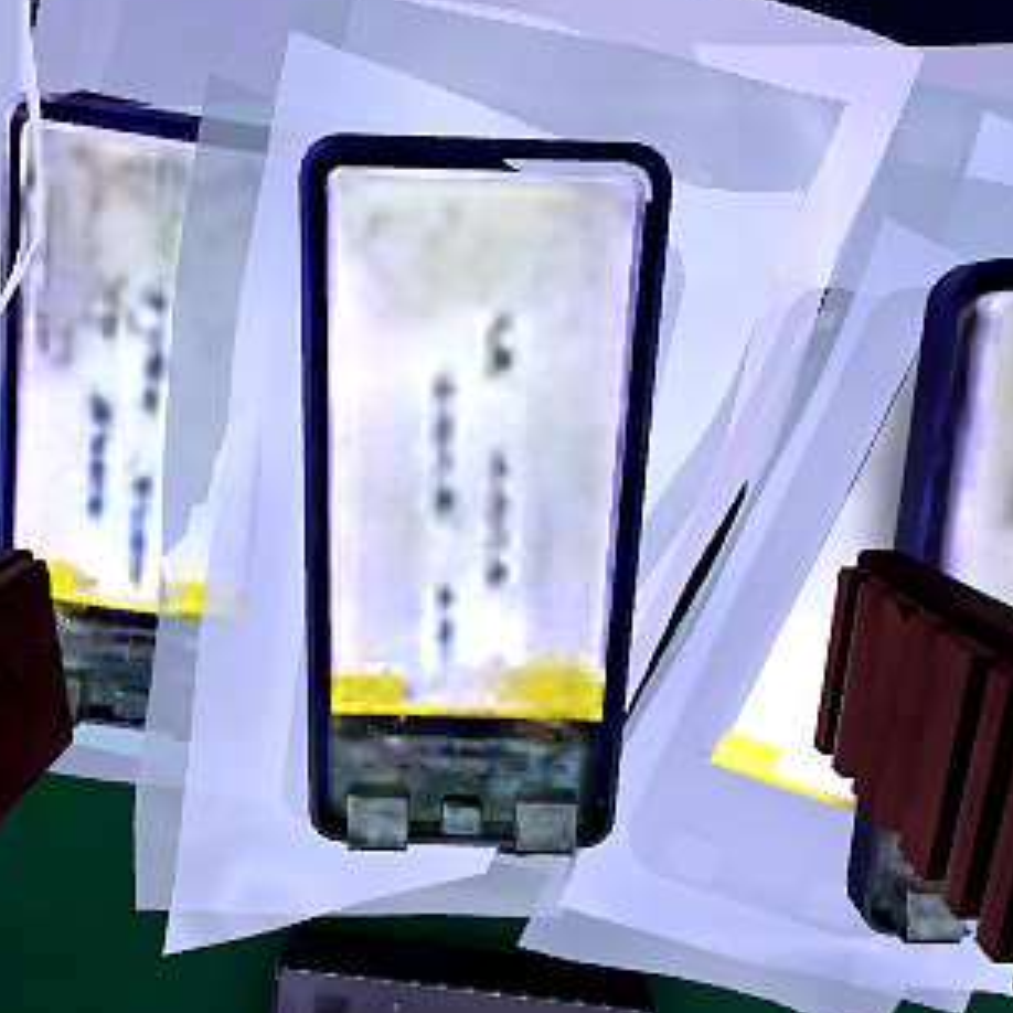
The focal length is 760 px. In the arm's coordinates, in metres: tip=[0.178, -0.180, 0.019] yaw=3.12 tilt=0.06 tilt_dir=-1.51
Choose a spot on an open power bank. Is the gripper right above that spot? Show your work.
Open power bank: at (514, 475)
Spot straight below the gripper: (449, 522)
Error right in the image ≈ 0.012 m
Error up in the image ≈ 0.009 m
Image right, in the arm's axes = (cos(yaw), sin(yaw)) = (cos(3.12), sin(3.12)) = (-1.000, 0.022)
Image up, in the arm's axes = (-sin(yaw), cos(yaw)) = (-0.022, -1.000)
Move = error right · image right + error up · image up = 0.012 · (-1.000, 0.022) + 0.009 · (-0.022, -1.000) = (-0.012, -0.009) m
Goal = tip + move = (0.178, -0.180) + (-0.012, -0.009) = (0.166, -0.189) m
Distance to move = √((-0.012)² + (-0.009)²) = 0.015 m
Lined up (within 0.02 m)? 0.015 < 0.02, so yes
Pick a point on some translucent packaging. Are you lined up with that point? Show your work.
Translucent packaging: at (1001, 153)
Spot straight below the gripper: (449, 522)
Error right in the image ≈ 0.110 m
Error up in the image ≈ 0.068 m
Image right, in the arm's axes = (cos(yaw), sin(yaw)) = (cos(3.12), sin(3.12)) = (-1.000, 0.022)
Image up, in the arm's axes = (-sin(yaw), cos(yaw)) = (-0.022, -1.000)
Move = error right · image right + error up · image up = 0.110 · (-1.000, 0.022) + 0.068 · (-0.022, -1.000) = (-0.111, -0.066) m
Goal = tip + move = (0.178, -0.180) + (-0.111, -0.066) = (0.067, -0.246) m
Distance to move = √((-0.111)² + (-0.066)²) = 0.129 m
Lined up (within 0.02 m)? 0.129 ≥ 0.02, so no
